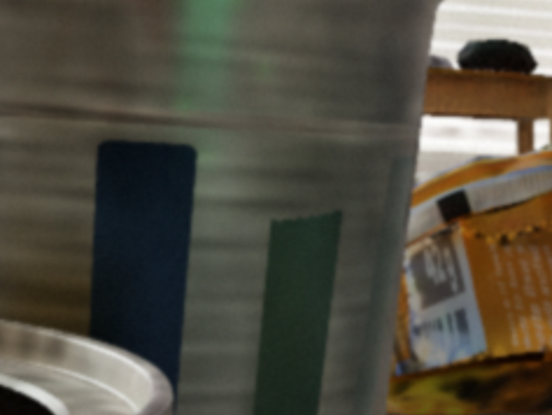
Q: Of the spot at pixel [119, 357] and the spot at pixel [401, 185], which is a longer way from the camera?
A: The spot at pixel [401, 185]
Q: Looking at this photo, would you say the spot at pixel [243, 404] is nearer to the camera than the spot at pixel [492, 278]?
A: Yep
Q: Tell me if the spot at pixel [45, 308] is beyond 0.2m from the camera.
A: Nope
Q: Using depth, how far is the spot at pixel [401, 185] from the spot at pixel [243, 404]?
A: About 0.038m
Q: Depth estimate for the spot at pixel [280, 411], please.
A: About 0.182m
Q: how far away is the spot at pixel [101, 294] from the camera in this shot
A: About 0.172m
